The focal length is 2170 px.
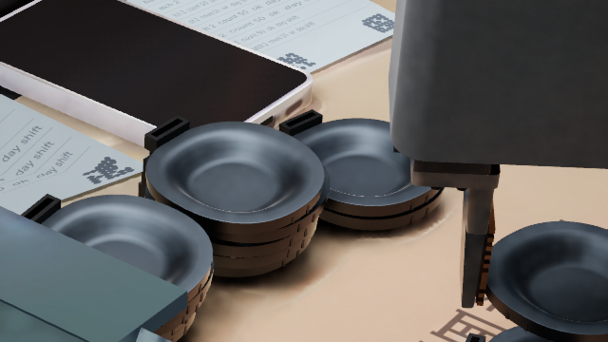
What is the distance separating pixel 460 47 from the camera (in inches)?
24.37

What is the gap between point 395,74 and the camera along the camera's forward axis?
25.43 inches

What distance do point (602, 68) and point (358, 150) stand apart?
235 mm

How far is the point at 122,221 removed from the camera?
0.751 meters

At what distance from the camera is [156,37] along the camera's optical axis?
91.8 centimetres

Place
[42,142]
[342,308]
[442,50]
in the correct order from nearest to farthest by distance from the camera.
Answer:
[442,50], [342,308], [42,142]

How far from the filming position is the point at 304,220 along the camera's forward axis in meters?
0.772

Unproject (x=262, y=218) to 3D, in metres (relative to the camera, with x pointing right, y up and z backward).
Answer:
(-0.014, -0.016, -0.757)

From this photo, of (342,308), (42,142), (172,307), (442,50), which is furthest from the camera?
(42,142)

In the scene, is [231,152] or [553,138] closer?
[553,138]

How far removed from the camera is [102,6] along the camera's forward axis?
939 mm

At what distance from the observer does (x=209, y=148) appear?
31.34 inches

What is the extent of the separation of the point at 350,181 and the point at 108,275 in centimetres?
45.6

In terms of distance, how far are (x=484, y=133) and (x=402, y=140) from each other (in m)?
0.025

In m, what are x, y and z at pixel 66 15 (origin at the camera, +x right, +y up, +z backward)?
(-0.102, 0.067, -0.930)

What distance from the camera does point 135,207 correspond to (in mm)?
752

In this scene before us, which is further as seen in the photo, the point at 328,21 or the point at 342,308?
the point at 328,21

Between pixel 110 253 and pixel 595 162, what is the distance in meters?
0.182

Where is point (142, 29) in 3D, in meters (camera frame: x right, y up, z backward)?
(-0.069, 0.060, -0.923)

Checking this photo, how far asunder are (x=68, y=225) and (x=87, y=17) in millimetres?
205

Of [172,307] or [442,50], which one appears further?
[442,50]

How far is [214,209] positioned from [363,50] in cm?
20.2

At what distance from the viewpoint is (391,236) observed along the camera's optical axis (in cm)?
81.8
